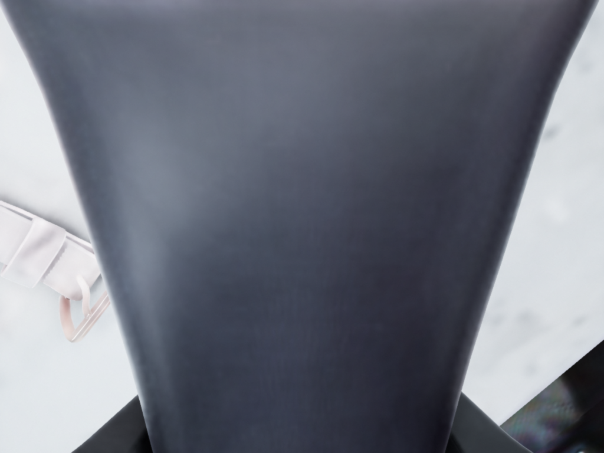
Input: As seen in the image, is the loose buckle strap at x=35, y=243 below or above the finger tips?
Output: above
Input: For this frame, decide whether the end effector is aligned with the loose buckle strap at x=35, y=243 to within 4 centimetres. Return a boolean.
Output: false
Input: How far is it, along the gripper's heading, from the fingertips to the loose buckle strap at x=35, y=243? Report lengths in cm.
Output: 8.2 centimetres
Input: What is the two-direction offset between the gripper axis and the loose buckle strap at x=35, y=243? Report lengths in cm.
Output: 8.1 centimetres to the left, then 1.7 centimetres down
